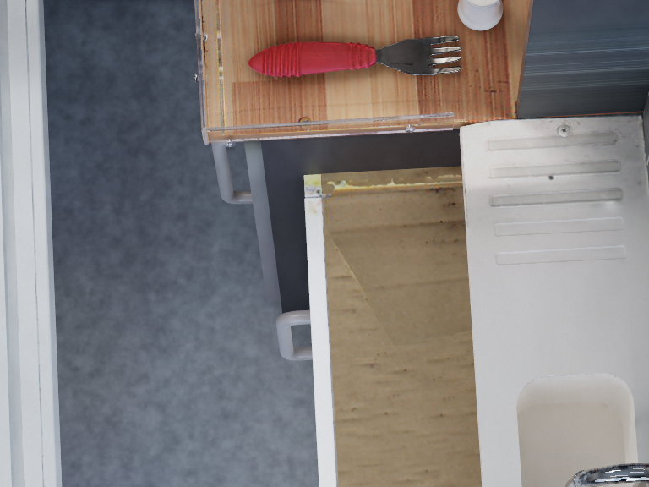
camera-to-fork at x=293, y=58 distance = 229 centimeters
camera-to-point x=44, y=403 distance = 226 centimeters
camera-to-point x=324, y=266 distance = 239 centimeters
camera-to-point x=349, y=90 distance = 230 centimeters
